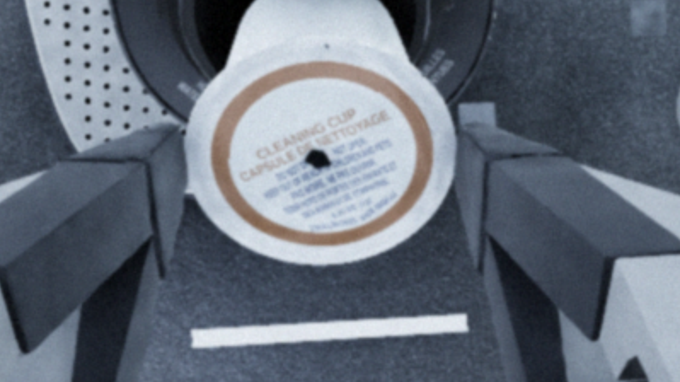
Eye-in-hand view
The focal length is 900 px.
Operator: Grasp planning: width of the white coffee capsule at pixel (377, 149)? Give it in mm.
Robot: 49
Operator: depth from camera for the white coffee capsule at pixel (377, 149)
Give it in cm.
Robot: 17
